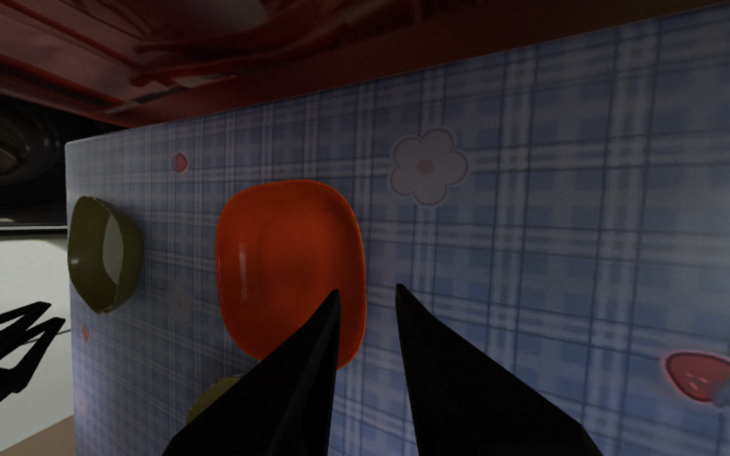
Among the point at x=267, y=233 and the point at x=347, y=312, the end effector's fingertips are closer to the point at x=347, y=312.
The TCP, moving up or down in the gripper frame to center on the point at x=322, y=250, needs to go 2 cm down.
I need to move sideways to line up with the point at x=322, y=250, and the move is 4 cm to the left.
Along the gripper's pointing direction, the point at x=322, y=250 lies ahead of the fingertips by 7 cm.
